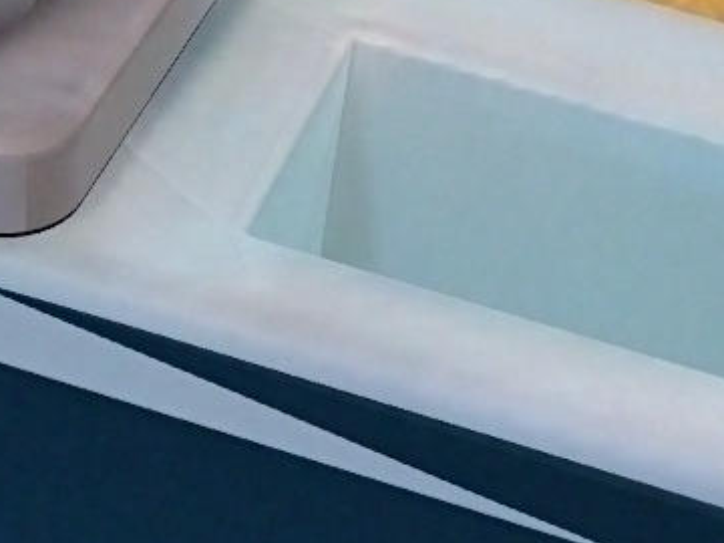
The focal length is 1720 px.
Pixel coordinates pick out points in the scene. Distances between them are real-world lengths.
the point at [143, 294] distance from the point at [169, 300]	2 millimetres.
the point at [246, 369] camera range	141 millimetres.
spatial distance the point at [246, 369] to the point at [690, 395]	36 millimetres.
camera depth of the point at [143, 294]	141 millimetres.
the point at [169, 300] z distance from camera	141 millimetres.
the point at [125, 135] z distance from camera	156 millimetres.
